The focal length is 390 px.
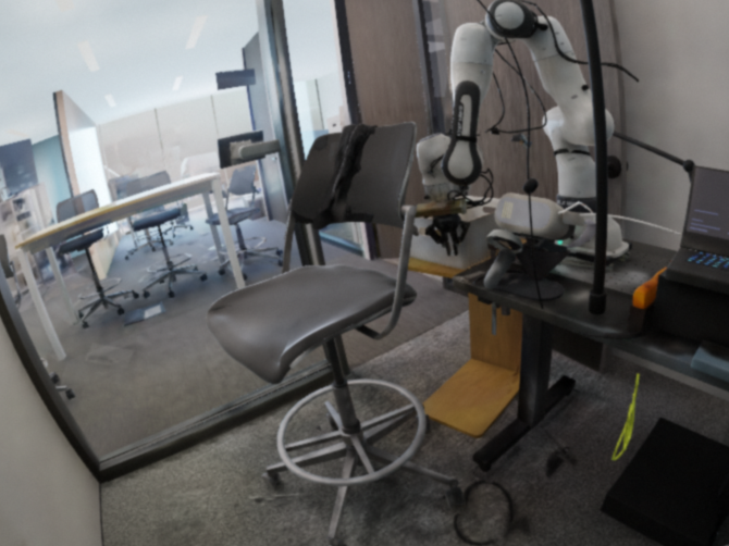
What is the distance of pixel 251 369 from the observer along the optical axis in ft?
2.67

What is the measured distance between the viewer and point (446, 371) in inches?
72.26

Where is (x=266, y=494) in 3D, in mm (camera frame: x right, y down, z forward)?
(-393, 829, 1298)

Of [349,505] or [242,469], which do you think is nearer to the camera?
[349,505]

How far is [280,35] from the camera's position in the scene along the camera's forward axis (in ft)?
4.52

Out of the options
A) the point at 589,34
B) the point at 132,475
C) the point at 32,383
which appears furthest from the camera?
the point at 132,475

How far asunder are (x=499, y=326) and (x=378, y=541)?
3.441ft

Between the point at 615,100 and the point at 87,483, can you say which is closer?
the point at 615,100

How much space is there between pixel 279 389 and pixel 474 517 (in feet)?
3.58

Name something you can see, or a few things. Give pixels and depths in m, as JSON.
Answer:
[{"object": "dark cloth", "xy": [335, 202], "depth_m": 1.199}, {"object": "office chair", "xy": [293, 320], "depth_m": 0.943}]

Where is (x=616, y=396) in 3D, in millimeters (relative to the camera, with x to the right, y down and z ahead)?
(1072, 534, 1383)

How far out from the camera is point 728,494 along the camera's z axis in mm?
612

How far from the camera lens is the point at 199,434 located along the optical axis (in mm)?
1600

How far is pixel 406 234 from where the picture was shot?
87.0cm

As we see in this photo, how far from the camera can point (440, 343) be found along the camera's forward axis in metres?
2.08

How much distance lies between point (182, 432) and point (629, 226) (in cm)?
219.3

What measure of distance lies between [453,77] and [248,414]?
5.282 ft

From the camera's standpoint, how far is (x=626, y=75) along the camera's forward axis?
117.1cm
